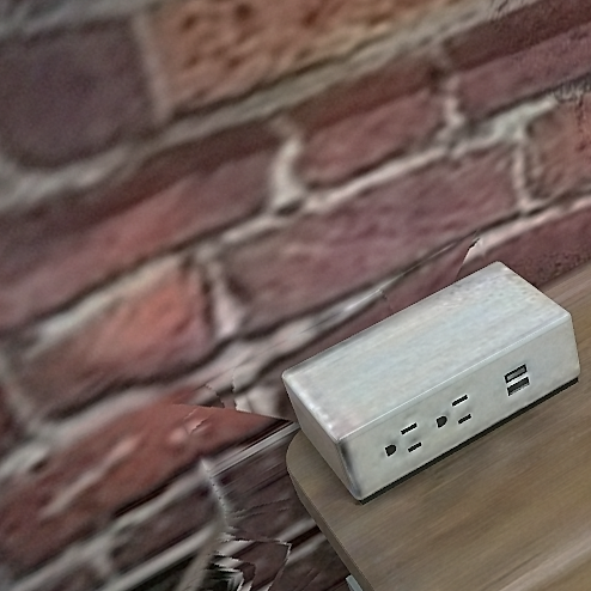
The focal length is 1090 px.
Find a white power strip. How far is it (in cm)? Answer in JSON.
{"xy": [437, 363], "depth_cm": 55.1}
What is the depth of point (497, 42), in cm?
57.6
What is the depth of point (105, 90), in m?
0.464
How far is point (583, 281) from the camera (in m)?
0.657
